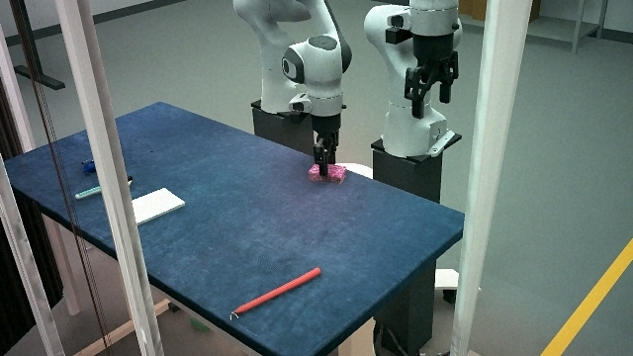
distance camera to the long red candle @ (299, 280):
4.2ft.
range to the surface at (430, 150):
5.7ft.
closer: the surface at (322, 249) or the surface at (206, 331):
The surface at (322, 249).
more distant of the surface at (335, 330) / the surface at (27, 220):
The surface at (27, 220).
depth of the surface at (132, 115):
6.8ft.
